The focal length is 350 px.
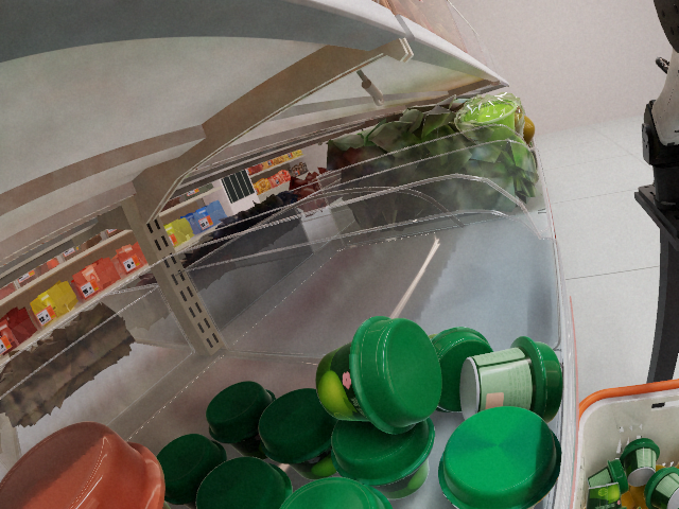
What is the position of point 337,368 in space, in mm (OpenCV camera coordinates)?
(-1, 54, 159)

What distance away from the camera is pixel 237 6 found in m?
0.079

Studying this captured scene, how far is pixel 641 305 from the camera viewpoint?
67.9 cm

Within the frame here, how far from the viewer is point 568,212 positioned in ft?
4.578

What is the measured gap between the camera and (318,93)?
36.6 cm

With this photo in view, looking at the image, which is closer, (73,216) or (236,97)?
(236,97)

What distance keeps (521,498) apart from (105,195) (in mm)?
452

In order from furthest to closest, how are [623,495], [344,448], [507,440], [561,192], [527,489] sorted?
[561,192]
[623,495]
[344,448]
[507,440]
[527,489]

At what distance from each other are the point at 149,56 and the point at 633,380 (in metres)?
0.878

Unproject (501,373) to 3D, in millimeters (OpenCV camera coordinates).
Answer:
(85, 63, 162)

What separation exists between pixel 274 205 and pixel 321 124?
14.51 inches

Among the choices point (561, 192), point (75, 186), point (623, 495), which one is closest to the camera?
point (75, 186)

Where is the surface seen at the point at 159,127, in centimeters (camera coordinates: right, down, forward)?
(-13.2, -9.3, 22.0)

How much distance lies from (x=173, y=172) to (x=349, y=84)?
0.725ft

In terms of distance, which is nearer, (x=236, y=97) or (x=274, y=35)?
(x=274, y=35)

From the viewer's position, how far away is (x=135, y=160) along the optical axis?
22.5 centimetres

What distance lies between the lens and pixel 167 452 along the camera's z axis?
7.69 inches

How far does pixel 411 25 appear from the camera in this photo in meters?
0.196

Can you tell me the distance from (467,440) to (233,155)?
1.630 feet

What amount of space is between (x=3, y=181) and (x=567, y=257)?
4.534ft

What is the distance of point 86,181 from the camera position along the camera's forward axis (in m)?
0.200

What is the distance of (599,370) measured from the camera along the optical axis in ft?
1.940

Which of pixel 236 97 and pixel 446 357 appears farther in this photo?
pixel 236 97
